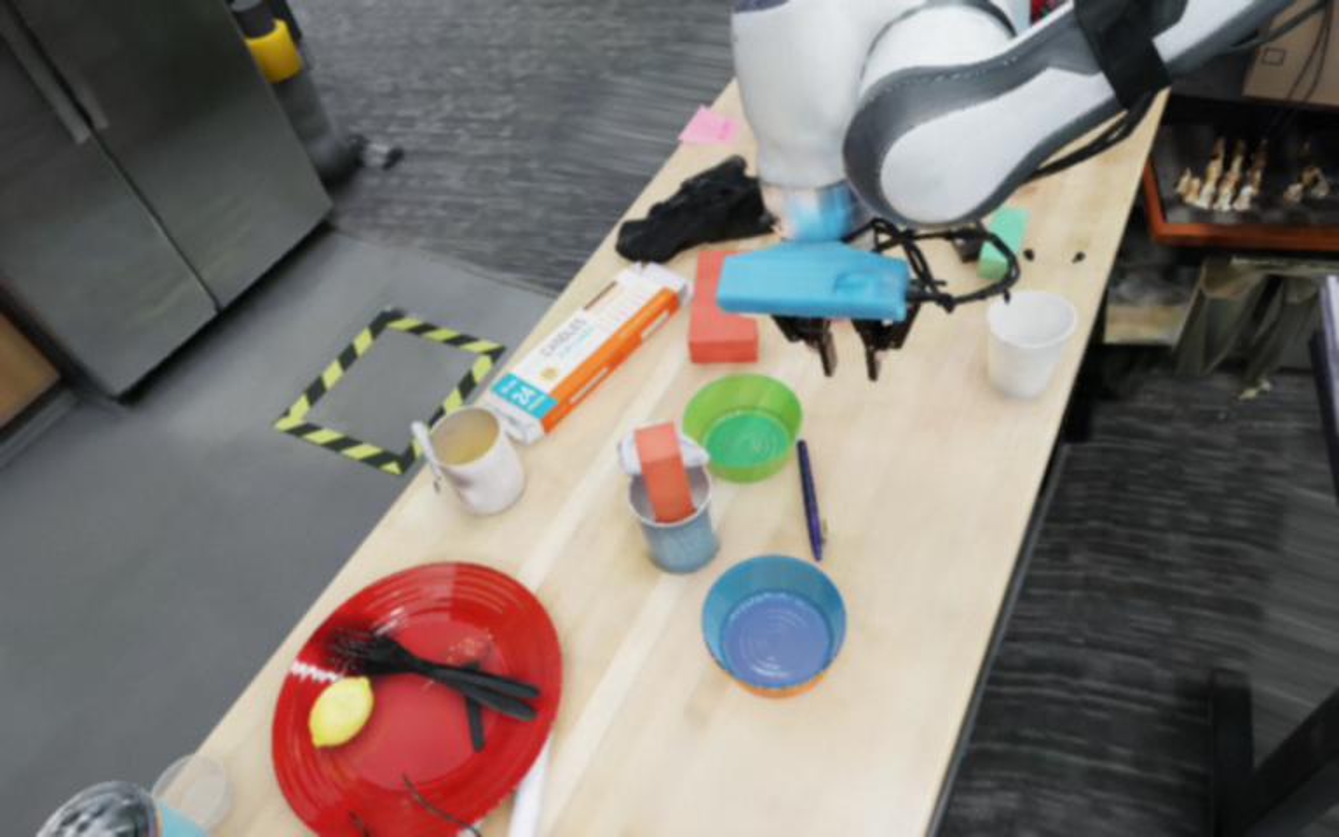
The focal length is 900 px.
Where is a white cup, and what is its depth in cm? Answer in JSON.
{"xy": [1013, 349], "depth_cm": 85.7}
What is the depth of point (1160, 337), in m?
2.059
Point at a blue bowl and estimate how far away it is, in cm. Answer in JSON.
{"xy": [787, 633], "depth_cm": 78.1}
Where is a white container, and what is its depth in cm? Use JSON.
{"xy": [450, 445], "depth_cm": 92.7}
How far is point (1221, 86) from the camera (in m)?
1.599
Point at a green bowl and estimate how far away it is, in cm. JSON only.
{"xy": [733, 412], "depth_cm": 95.9}
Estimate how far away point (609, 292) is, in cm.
107.6
